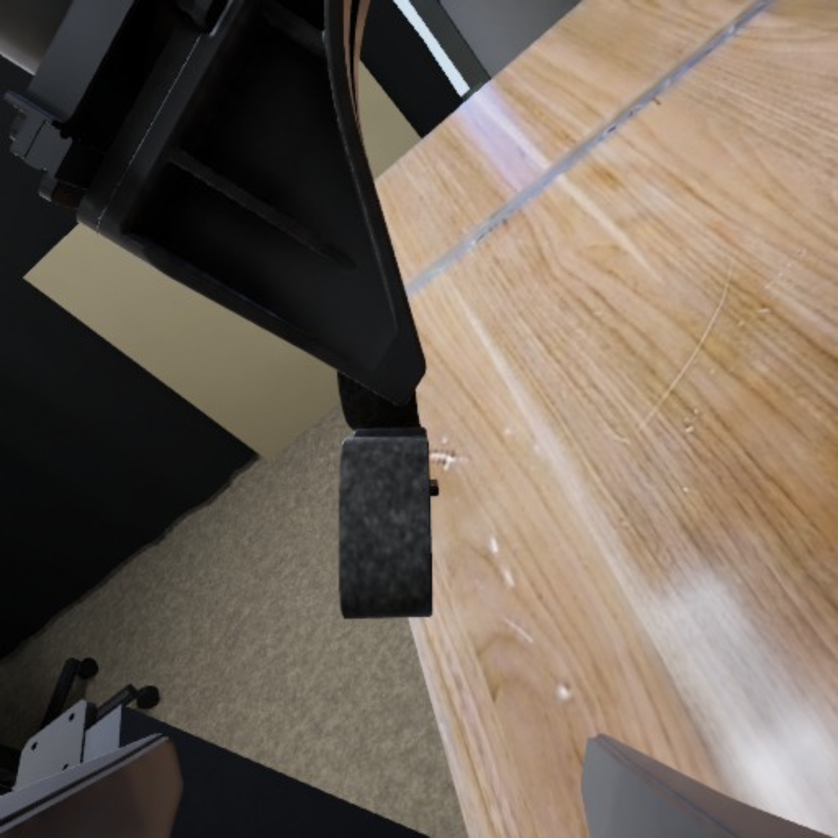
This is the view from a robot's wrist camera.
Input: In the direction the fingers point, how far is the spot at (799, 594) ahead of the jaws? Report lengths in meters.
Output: 0.155
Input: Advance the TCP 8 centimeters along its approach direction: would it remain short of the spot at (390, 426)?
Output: Yes
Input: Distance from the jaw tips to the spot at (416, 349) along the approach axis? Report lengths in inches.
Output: 4.1
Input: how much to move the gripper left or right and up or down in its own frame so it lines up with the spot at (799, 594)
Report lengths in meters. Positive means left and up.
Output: [-0.152, -0.111]
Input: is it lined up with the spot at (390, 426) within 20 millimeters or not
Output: Yes
